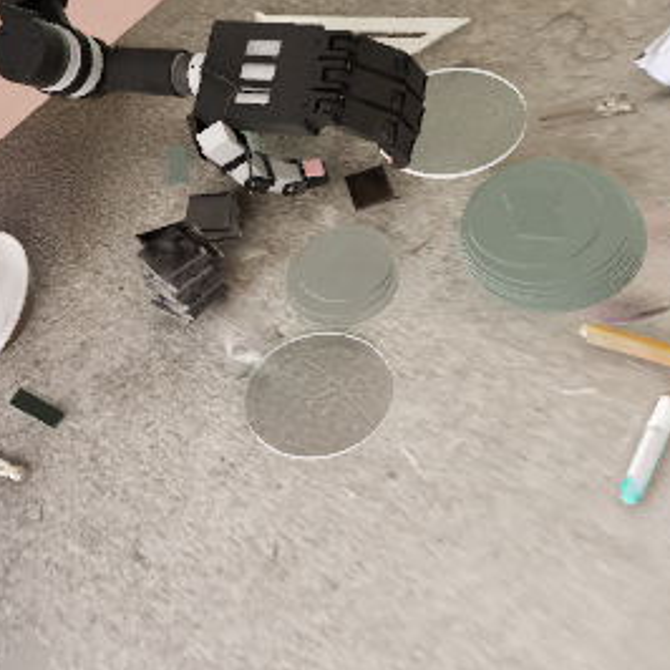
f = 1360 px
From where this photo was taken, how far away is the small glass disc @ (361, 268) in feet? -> 4.5 feet
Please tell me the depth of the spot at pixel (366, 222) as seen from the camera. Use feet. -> 4.7 feet
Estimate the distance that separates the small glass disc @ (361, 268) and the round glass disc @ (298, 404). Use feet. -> 0.5 feet
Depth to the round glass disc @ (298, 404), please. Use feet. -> 4.3 feet
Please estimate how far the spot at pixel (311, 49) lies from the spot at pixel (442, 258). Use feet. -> 0.8 feet
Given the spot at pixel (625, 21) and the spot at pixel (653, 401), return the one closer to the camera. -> the spot at pixel (653, 401)
